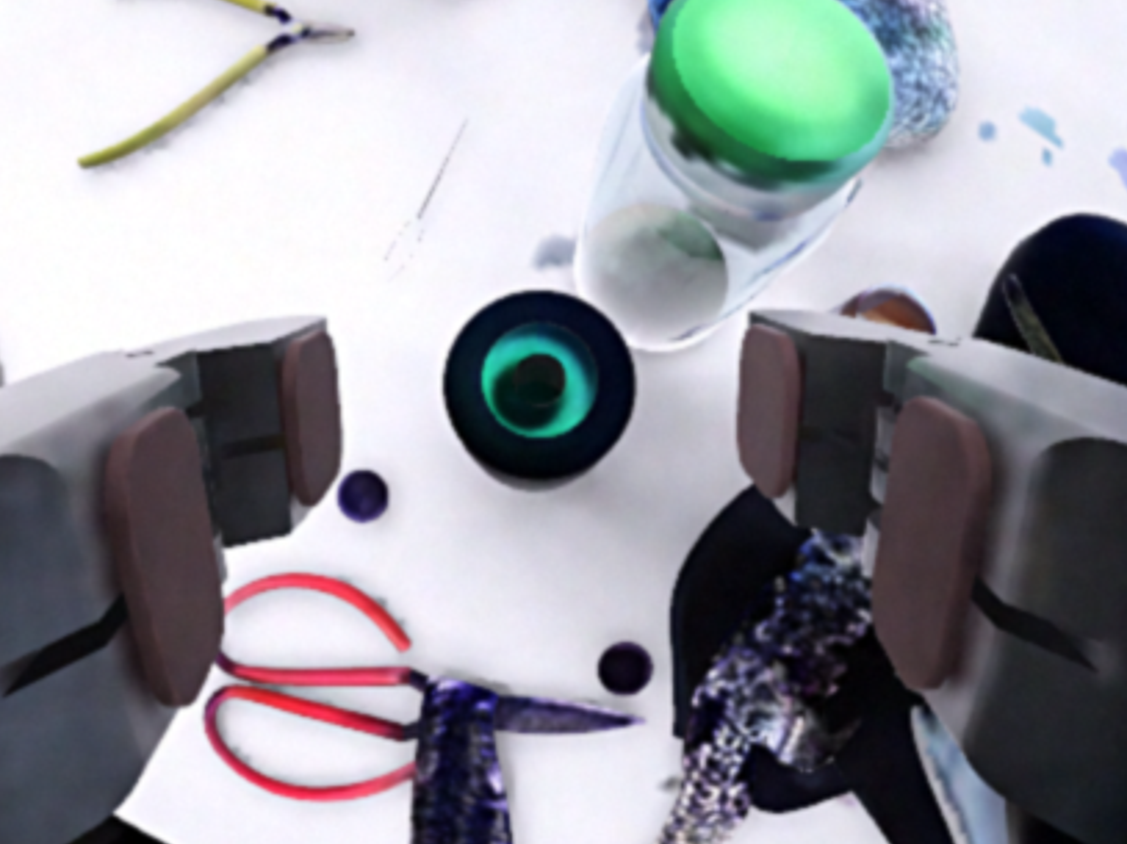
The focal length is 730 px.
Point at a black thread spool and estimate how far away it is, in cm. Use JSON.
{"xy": [521, 347], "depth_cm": 16.9}
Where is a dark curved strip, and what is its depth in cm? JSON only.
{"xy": [463, 826], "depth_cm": 27.6}
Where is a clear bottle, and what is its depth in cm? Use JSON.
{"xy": [707, 272], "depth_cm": 17.1}
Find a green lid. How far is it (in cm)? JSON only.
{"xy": [740, 42], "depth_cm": 12.3}
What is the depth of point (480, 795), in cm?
27.4
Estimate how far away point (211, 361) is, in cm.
10.4
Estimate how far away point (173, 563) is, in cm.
6.7
